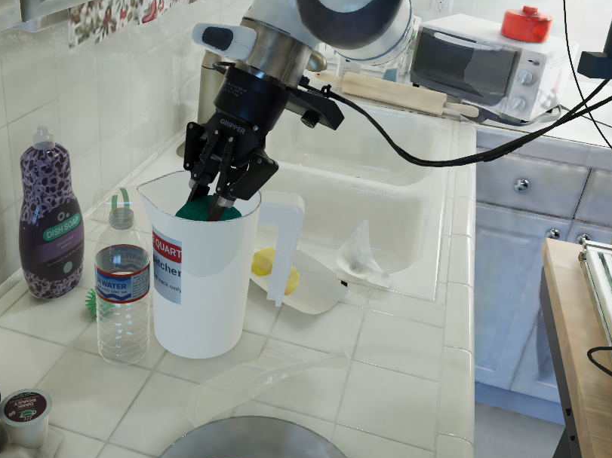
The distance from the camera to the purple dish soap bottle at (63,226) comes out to 32.4 inches.
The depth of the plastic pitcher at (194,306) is 29.6 inches.
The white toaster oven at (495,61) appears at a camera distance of 65.1 inches.
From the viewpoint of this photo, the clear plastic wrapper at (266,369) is 31.2 inches away.
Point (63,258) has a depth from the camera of 33.3 inches.
